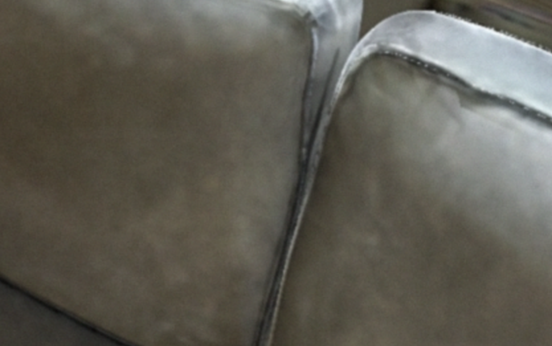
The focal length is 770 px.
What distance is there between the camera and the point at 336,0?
664 mm

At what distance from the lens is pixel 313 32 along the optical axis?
652 millimetres

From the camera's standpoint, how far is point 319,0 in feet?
2.140

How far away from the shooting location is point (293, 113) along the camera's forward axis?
691 mm

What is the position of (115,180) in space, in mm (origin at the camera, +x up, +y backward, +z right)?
(-8, -772, -159)

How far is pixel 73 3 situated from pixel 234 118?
186 millimetres

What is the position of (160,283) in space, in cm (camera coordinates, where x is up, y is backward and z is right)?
(-11.5, -81.7, -12.1)

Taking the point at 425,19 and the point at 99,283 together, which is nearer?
the point at 425,19

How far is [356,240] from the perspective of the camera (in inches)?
26.35

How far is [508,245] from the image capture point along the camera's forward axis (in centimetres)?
59.7

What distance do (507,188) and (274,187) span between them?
0.750 ft

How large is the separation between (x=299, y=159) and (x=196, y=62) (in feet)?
0.425

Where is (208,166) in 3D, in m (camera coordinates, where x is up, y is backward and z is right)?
(0.007, -0.729, -0.064)

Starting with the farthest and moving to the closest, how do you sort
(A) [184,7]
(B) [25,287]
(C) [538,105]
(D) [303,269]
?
(B) [25,287], (D) [303,269], (A) [184,7], (C) [538,105]

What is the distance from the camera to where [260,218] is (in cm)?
74.5

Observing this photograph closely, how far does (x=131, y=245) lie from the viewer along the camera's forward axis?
80.6 cm

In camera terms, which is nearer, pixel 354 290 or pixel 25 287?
pixel 354 290

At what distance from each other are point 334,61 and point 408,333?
0.248 metres

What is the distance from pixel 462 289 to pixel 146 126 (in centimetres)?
32.7

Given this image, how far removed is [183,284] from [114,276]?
0.084 metres

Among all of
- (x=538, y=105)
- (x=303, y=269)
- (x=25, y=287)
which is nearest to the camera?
(x=538, y=105)

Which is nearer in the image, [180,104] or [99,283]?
[180,104]

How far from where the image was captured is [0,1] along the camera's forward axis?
743 millimetres
